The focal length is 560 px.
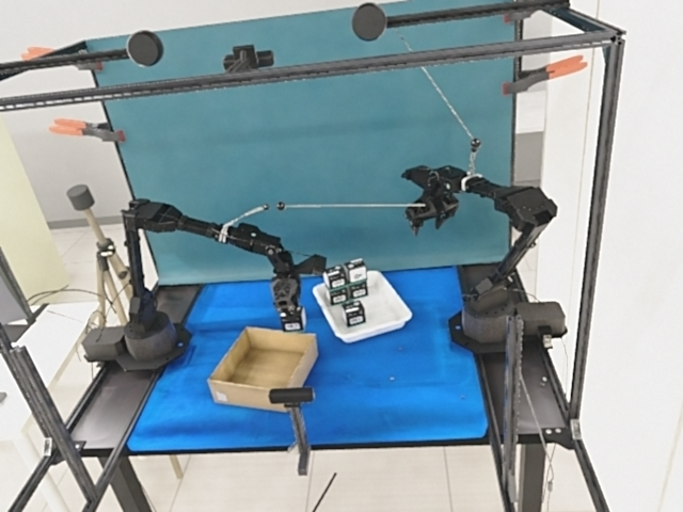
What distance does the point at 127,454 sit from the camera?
1.336 meters

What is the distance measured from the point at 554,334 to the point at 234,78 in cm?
101.8

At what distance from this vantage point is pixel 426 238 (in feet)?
5.979

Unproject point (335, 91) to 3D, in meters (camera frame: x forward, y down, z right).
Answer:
(1.611, -0.471, -0.017)

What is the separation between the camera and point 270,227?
72.44 inches

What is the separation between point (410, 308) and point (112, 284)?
3.357 ft

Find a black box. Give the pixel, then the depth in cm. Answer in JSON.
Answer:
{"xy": [285, 321], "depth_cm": 148.1}

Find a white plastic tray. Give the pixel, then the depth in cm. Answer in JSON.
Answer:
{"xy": [381, 292], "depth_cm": 175.6}

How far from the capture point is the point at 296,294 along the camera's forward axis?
4.662 feet

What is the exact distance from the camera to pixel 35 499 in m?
2.147

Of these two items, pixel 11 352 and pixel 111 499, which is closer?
pixel 11 352

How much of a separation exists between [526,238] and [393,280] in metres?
0.675

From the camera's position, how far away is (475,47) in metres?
0.831

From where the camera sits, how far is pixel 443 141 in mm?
1662

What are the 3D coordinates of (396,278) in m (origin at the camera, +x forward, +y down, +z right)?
(1.831, 0.075, 0.178)

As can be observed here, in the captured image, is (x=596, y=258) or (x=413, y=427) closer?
(x=596, y=258)

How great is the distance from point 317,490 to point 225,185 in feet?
3.722

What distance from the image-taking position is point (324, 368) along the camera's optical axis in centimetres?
148.8

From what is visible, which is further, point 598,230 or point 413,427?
point 413,427
